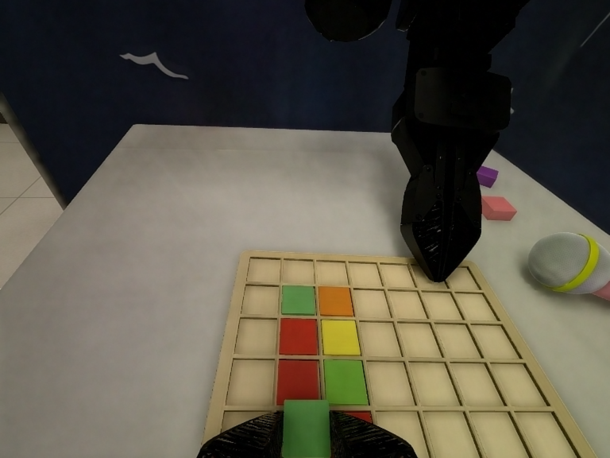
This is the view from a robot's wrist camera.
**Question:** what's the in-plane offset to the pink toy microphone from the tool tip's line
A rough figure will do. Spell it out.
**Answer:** Right by twenty-one centimetres, up by eight centimetres

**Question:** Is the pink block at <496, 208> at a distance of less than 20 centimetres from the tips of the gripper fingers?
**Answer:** No

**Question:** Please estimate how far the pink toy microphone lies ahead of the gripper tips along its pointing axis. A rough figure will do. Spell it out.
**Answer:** Seven centimetres

